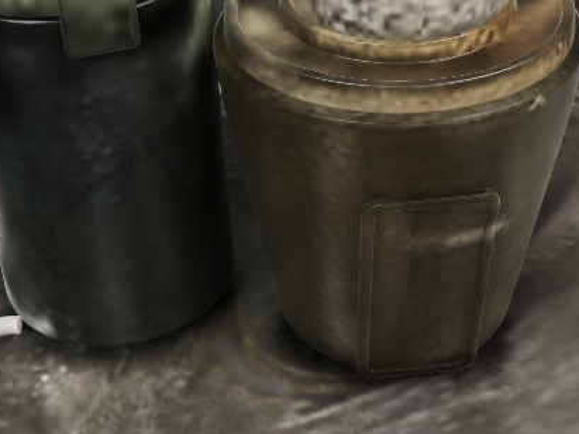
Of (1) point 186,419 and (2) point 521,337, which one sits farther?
(2) point 521,337

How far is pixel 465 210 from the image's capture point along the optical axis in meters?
0.324

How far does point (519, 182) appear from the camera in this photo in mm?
329

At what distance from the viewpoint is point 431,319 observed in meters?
0.358

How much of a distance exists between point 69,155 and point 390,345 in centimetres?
11.9

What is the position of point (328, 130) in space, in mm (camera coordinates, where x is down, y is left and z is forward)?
(-24, -11, 306)

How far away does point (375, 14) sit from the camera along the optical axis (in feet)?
1.006

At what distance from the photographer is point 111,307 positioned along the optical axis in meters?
0.381

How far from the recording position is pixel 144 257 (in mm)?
372

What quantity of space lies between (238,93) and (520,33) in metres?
0.083

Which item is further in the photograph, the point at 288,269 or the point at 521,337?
the point at 521,337

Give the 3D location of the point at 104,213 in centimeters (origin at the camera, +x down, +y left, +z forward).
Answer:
(-0.1, 5.9, 35.8)

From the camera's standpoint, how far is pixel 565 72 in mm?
318

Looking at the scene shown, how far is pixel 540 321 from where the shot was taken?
0.398 metres

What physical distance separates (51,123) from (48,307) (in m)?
0.078
